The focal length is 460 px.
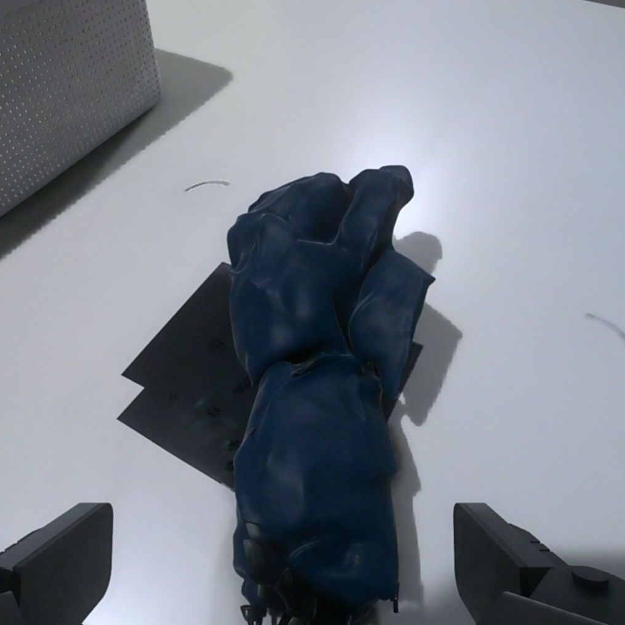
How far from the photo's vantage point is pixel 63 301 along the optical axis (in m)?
0.302

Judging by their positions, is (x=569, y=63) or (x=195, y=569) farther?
(x=569, y=63)

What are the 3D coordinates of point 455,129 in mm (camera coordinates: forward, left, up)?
(423, -131, 167)

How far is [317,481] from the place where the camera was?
18.2cm

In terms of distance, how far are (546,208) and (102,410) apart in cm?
34.3

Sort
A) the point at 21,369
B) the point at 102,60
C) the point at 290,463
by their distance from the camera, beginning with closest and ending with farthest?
the point at 290,463, the point at 21,369, the point at 102,60

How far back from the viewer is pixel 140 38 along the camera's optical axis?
1.287 ft

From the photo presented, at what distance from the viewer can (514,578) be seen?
0.082m

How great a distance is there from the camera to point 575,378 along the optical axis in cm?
27.3

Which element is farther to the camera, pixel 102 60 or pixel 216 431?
pixel 102 60

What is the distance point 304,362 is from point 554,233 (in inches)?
9.16

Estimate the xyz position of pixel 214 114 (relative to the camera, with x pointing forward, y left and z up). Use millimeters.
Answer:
(432, 92, 185)

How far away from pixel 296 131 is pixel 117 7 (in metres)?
0.167

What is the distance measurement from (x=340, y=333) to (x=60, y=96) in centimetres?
29.4

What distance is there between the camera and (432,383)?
270 mm

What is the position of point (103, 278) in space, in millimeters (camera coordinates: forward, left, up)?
(314, 142, 23)

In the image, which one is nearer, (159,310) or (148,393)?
(148,393)

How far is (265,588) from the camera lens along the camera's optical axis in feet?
0.615

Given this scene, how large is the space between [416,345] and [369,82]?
0.314 m

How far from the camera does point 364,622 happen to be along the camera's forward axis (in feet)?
0.661

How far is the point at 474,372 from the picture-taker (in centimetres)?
27.5

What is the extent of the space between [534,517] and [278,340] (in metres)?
0.152

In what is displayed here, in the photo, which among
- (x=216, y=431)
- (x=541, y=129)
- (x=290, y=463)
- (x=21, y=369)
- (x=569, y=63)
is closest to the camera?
(x=290, y=463)
